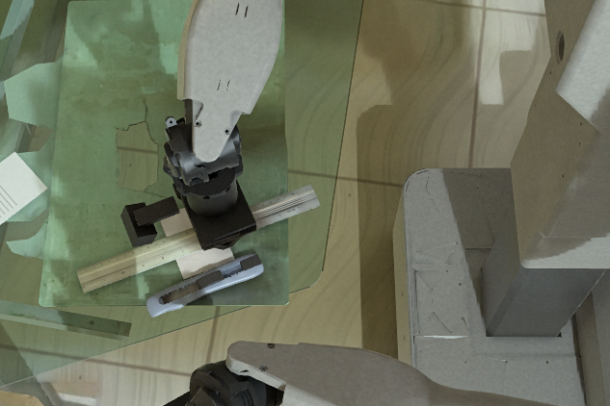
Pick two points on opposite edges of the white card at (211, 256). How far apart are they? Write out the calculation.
Physical size ≈ 6.6 cm
Endpoints: (180, 269), (231, 249)
Apparent size = √((231 - 180)² + (269 - 249)²) = 55 px
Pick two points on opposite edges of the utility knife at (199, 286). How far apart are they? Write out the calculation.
Physical size ≈ 14.5 cm
Endpoints: (147, 309), (261, 261)
Apparent size = √((261 - 147)² + (309 - 261)²) = 124 px
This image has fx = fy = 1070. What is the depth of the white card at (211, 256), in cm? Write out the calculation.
Distance from the camera = focal length × physical size / apparent size = 1070 × 6.6 / 55 = 128.4 cm
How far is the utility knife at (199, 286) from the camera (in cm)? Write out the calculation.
Distance from the camera = focal length × physical size / apparent size = 1070 × 14.5 / 124 = 125.1 cm
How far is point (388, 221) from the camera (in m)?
2.101
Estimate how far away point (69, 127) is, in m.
1.368
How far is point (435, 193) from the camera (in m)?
1.858
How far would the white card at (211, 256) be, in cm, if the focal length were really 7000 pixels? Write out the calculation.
Distance from the camera = focal length × physical size / apparent size = 7000 × 6.6 / 55 = 840.0 cm
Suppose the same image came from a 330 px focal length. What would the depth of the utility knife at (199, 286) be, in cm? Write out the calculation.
Distance from the camera = focal length × physical size / apparent size = 330 × 14.5 / 124 = 38.6 cm
